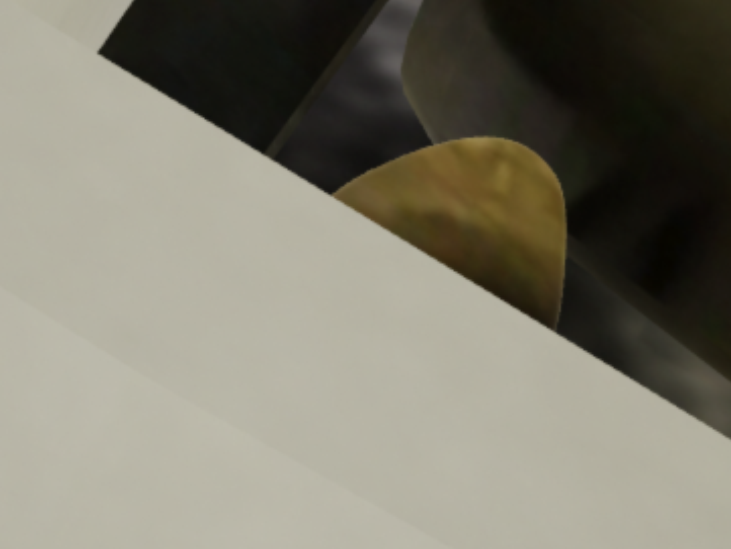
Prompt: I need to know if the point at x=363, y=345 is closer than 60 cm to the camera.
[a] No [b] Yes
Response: [b] Yes

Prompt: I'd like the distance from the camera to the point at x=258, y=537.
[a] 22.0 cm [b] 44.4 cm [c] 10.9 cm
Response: [b] 44.4 cm

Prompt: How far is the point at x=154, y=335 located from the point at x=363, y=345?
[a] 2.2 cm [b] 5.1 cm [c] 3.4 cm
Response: [a] 2.2 cm

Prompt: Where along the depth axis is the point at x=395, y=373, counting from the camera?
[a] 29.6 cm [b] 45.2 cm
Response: [b] 45.2 cm

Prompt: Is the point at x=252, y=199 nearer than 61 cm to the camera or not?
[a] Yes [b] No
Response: [a] Yes

